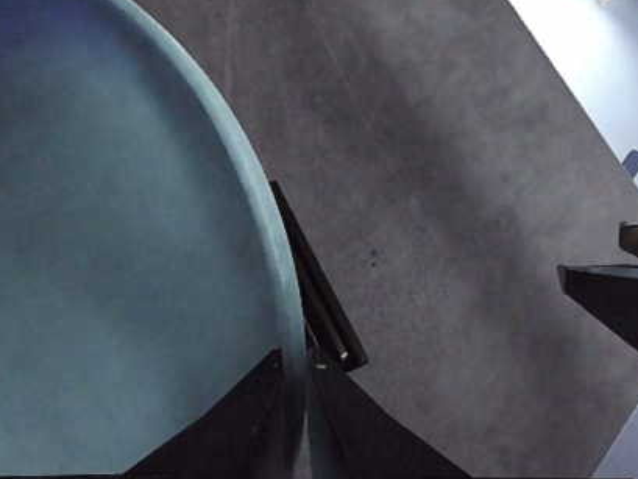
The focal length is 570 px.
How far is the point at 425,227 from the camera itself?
1.541 ft

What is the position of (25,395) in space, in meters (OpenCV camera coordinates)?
(-0.108, 0.057, 0.209)

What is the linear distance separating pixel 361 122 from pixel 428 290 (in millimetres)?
151

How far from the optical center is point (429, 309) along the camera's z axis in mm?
443

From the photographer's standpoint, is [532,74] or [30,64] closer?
[30,64]

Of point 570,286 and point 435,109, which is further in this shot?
point 435,109

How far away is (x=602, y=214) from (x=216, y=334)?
0.544 meters

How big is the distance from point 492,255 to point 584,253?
4.82 inches

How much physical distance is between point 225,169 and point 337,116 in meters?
0.337

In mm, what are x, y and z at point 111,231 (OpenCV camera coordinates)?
(-63, -2, 171)

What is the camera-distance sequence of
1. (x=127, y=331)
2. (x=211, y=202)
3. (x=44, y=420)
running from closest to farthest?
(x=211, y=202)
(x=127, y=331)
(x=44, y=420)

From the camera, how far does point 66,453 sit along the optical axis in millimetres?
200

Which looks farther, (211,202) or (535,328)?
(535,328)

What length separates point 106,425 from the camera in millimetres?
186

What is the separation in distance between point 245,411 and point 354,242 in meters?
0.340

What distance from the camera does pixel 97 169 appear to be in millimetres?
170

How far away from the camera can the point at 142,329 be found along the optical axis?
170 millimetres

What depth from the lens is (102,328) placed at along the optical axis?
180mm

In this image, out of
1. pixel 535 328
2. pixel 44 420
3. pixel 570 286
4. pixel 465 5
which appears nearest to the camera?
pixel 44 420

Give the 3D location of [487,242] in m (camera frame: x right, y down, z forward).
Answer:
(0.147, 0.002, 0.497)

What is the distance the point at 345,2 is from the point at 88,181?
41.1 cm

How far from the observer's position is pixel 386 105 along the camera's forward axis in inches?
19.56

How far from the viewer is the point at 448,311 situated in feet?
1.480
